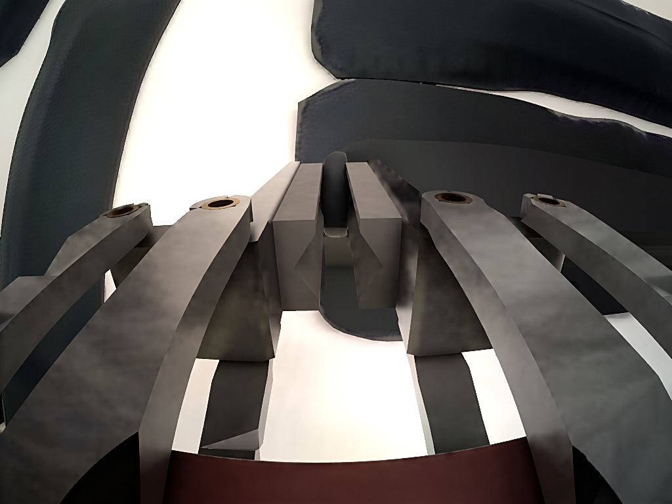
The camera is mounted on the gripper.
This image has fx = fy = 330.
Input: How far is the point at (640, 230) from where the picture was taken? (in mm)
Output: 135
Input: How far is the point at (207, 116) from where the picture was taken? (in mm)
Output: 204
Input: How far is the point at (107, 279) from where the picture was taken? (in mm)
Output: 199
Input: How far is the point at (452, 56) from where the picture was taken? (in mm)
Output: 185
Input: How far is the point at (272, 141) from where the picture was taken? (in mm)
Output: 204
Input: How far is the point at (608, 94) from where the picture was taken? (in mm)
Output: 192
Input: From the camera, how far is the point at (413, 147)? (in mm)
Output: 133
